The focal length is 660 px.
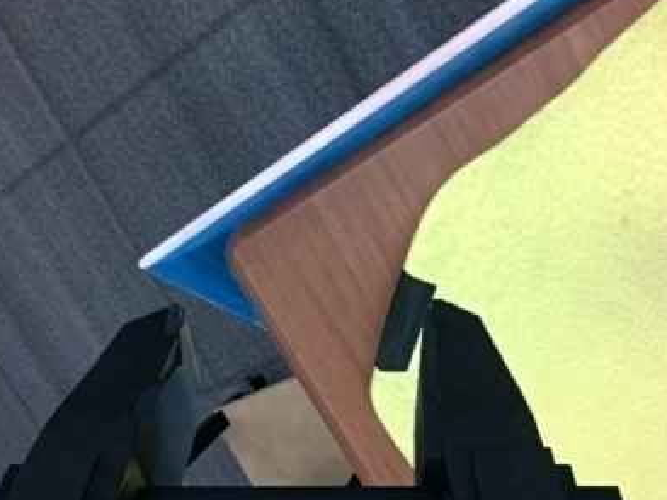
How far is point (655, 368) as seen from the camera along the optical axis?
0.248m

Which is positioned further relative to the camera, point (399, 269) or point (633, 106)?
point (399, 269)

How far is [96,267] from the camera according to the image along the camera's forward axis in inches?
48.17

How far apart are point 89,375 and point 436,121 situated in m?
0.181

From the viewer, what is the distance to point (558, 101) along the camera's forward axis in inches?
9.30

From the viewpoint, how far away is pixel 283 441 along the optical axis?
3.228 feet

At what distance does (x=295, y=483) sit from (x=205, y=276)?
73.8cm

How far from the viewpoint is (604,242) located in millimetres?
242

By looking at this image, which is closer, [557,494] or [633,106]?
[557,494]

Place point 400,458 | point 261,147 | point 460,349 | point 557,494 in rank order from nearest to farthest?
point 557,494
point 460,349
point 400,458
point 261,147

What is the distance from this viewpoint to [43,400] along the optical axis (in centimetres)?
138.9

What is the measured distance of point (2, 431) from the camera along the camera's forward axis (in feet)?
4.825

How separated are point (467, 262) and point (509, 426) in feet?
0.559

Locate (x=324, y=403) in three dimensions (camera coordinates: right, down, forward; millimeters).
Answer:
(-4, 75, 316)

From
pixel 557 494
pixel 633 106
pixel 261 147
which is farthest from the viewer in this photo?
pixel 261 147

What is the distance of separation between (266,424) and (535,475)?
937 mm

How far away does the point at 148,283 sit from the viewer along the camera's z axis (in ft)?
3.894

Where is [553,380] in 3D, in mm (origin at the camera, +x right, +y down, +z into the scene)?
(91, 54, 266)

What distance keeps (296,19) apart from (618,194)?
0.787 meters

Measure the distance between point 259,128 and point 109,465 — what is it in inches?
37.35

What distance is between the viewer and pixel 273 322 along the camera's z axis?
0.313 m

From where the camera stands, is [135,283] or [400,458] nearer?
[400,458]

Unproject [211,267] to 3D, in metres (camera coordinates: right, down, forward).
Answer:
(-0.065, 0.010, 0.357)
